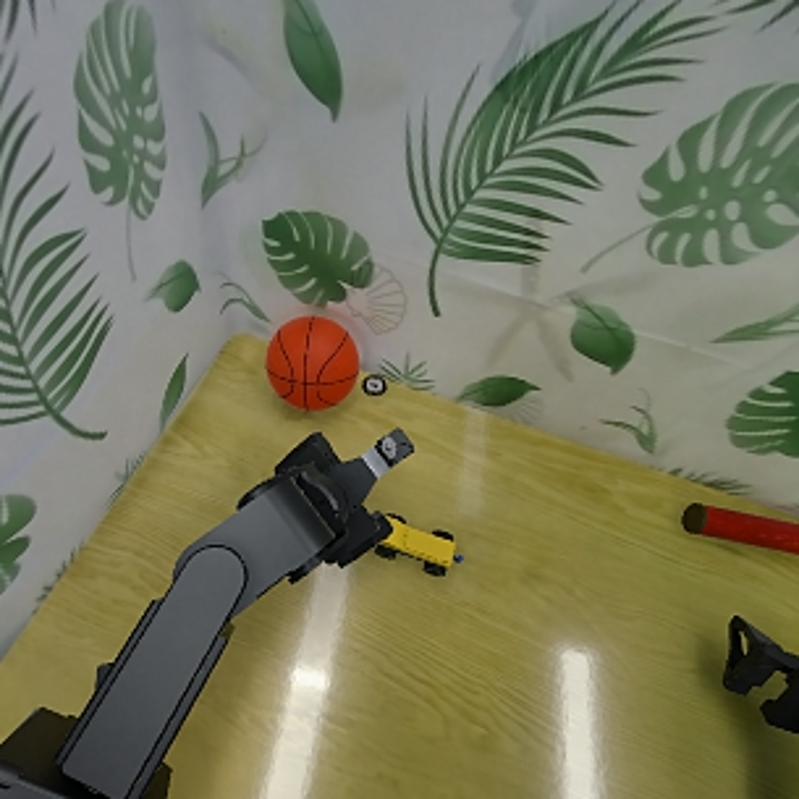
1. What would you say the width of the orange basketball at pixel [294, 370] is? (Unit: cm)
12.3
2. From where this photo was taken, how far away is the red cylinder at pixel [766, 533]? (Unit: cm)
52.9
3. How much distance separates the camera from the orange basketball at pixel [294, 370]? (Unit: cm)
53.7
4. how far is the orange basketball at pixel [294, 370] from the red cylinder at pixel [766, 533] in real life
(Unit: cm)
62.1
